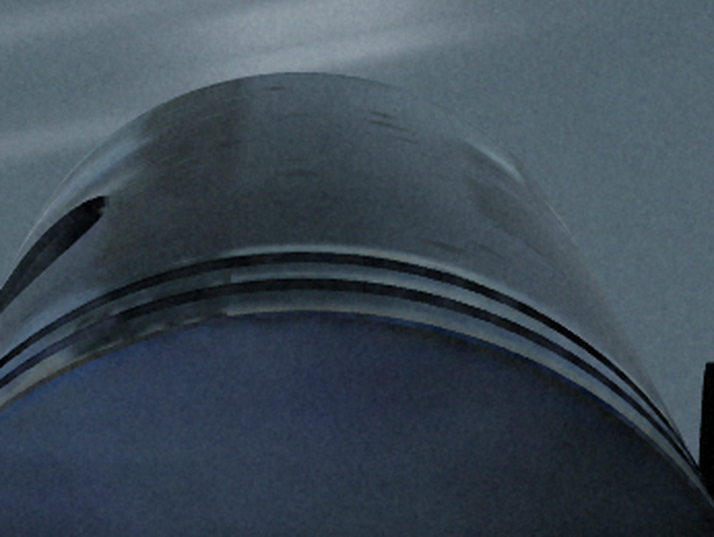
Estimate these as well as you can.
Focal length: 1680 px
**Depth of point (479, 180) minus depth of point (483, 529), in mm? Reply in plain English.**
Close to 34 mm.

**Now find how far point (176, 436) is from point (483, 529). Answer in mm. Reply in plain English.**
Around 18 mm, point to point.

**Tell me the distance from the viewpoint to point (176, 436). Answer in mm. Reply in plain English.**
It's about 91 mm away.

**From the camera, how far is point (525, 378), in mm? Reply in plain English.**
92 mm or so.

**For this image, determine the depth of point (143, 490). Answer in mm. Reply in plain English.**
It's about 92 mm away.

